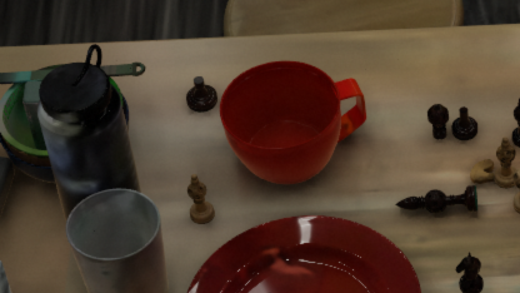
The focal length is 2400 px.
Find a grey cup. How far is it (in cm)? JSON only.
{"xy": [110, 262], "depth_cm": 252.4}
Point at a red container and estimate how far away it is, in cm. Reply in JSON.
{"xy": [269, 105], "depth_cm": 278.4}
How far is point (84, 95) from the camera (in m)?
2.545
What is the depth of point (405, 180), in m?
2.730
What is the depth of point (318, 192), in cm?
272.5
